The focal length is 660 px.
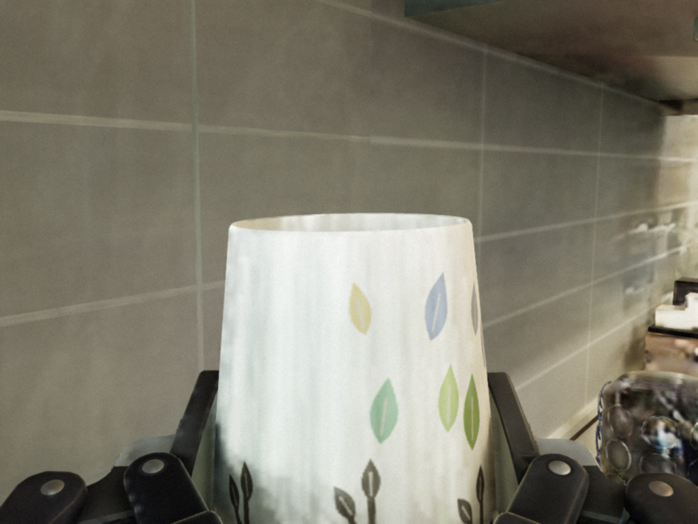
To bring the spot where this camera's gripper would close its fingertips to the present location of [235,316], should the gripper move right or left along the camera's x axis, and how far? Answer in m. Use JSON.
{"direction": "left", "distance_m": 0.027}

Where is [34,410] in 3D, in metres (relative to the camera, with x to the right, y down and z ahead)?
(-0.170, 0.080, 0.355)

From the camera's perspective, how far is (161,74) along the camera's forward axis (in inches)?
15.72

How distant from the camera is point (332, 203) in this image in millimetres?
538

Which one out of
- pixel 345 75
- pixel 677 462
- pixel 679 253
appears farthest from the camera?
pixel 679 253

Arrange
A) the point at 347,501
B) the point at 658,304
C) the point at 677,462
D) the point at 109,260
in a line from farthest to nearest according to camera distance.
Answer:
the point at 658,304, the point at 677,462, the point at 109,260, the point at 347,501

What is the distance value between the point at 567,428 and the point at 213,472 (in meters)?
0.948

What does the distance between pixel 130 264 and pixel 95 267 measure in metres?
0.023

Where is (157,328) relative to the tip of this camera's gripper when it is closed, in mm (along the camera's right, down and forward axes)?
(-122, 7, 226)

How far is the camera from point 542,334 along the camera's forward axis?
92.3cm

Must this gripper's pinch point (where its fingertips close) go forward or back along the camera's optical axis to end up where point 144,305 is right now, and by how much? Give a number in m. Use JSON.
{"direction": "forward", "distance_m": 0.217}

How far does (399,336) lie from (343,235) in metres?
0.024

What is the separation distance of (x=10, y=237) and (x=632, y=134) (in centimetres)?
109.8

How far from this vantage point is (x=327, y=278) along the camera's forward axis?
0.134 metres

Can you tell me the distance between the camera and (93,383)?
15.04 inches

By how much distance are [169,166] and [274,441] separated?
0.995 ft

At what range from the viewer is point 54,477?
0.131 m

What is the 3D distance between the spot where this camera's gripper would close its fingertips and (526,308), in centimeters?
72.1

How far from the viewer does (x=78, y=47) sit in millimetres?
357

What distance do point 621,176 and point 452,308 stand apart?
111.4cm

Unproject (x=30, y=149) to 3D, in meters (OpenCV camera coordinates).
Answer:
(-0.165, -0.058, 0.341)

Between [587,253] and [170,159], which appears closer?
[170,159]

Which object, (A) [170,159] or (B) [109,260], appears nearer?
(B) [109,260]

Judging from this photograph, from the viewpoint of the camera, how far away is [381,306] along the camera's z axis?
134 mm

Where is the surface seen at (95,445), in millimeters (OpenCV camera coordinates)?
(-149, 107, 386)

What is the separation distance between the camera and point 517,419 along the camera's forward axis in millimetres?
155

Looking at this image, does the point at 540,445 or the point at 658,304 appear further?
the point at 658,304
